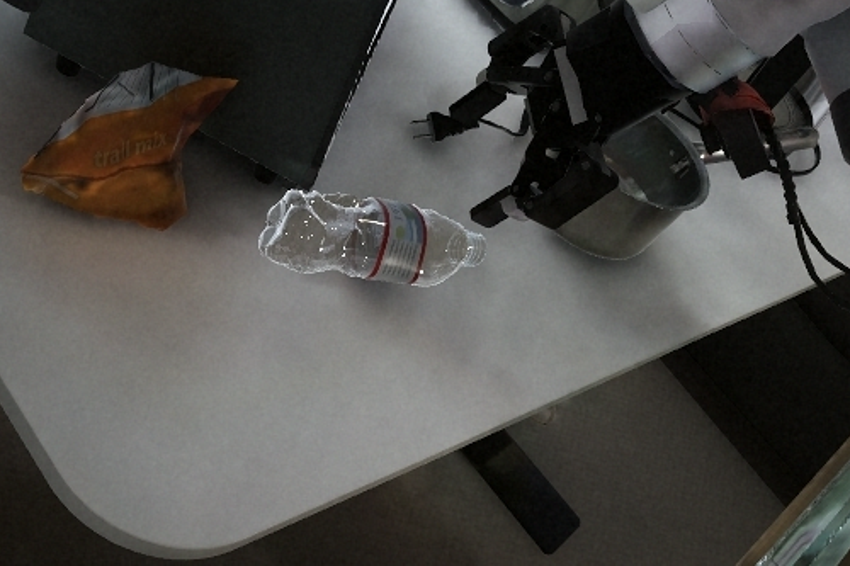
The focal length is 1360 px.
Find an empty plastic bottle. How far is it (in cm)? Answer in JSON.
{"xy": [408, 233], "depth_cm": 96.3}
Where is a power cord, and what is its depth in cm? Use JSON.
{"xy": [436, 123], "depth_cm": 112.6}
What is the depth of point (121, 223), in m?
0.901
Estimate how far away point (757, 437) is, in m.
2.293
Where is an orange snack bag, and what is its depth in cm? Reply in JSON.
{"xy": [101, 174], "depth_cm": 87.1}
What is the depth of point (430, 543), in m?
1.844
